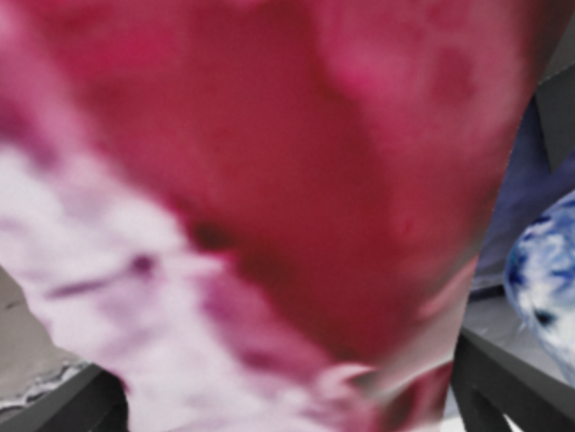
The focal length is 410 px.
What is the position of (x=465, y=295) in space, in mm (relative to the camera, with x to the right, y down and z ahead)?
(33, 14, 79)

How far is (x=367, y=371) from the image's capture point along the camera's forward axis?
88 millimetres

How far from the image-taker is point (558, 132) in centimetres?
11.2

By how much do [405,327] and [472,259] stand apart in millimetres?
17

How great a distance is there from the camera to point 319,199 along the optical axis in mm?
56

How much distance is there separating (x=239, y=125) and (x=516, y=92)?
3.3 centimetres

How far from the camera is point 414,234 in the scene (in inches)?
2.38

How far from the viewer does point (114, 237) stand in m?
0.061

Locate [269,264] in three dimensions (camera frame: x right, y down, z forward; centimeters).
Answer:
(-0.3, 0.7, 6.6)

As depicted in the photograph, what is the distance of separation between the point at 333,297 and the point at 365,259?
0.43 inches

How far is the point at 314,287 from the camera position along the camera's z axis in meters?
0.069

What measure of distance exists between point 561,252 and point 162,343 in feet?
0.392

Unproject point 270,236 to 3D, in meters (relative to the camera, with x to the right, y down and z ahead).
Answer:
(-0.002, 0.002, 0.061)

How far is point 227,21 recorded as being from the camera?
0.040m

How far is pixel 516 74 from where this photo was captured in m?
0.045

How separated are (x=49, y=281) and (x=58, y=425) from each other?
2.9cm

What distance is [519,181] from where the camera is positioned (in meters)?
0.130
